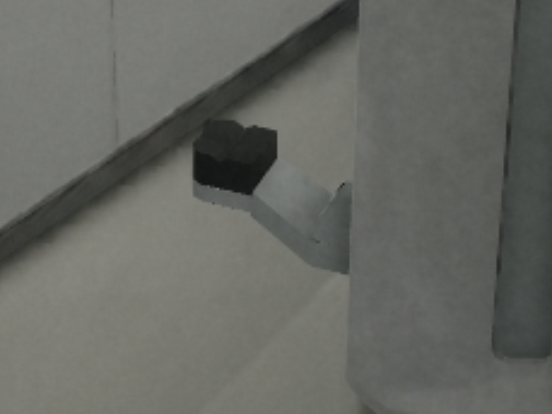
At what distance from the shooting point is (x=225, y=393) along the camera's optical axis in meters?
2.041

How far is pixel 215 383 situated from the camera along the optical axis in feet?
6.649

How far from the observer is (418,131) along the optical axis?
0.713 meters

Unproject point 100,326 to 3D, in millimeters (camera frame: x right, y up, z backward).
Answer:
(-111, -75, -1885)

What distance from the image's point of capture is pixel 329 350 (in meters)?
2.143

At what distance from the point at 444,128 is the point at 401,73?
17 mm

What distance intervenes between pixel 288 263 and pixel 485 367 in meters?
1.312

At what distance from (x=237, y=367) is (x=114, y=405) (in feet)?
0.456

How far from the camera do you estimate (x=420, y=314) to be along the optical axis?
74.1 centimetres

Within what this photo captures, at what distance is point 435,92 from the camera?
2.315 feet

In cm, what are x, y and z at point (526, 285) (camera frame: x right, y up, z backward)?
(6.1, -1.9, -72.8)

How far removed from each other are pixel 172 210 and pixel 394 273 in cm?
117.7

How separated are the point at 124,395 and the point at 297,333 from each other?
200 millimetres

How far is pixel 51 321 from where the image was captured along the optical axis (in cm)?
183.8

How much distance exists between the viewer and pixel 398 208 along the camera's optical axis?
72.7 cm

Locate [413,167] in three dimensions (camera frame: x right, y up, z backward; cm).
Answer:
(3.3, 1.0, -71.9)

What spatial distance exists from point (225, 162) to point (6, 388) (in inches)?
42.79

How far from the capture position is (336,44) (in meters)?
2.011
